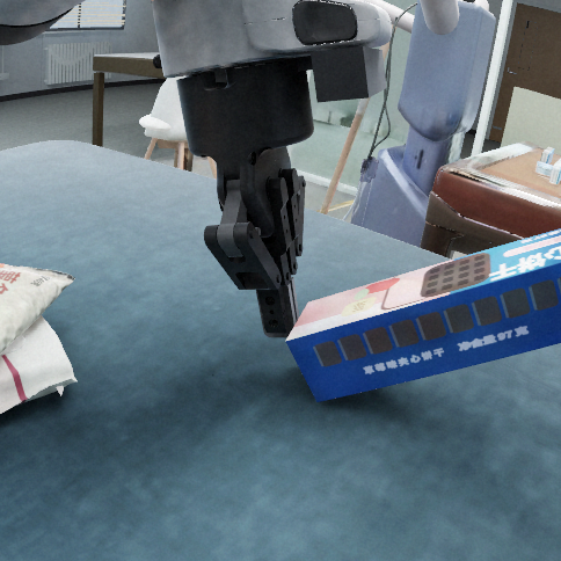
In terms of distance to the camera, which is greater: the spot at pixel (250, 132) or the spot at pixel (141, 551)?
The spot at pixel (250, 132).
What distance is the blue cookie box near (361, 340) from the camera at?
~12.3in.
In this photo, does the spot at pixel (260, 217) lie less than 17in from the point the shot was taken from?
Yes.
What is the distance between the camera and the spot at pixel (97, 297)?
~17.0in.
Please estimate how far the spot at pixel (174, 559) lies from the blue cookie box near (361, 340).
~6.4in.
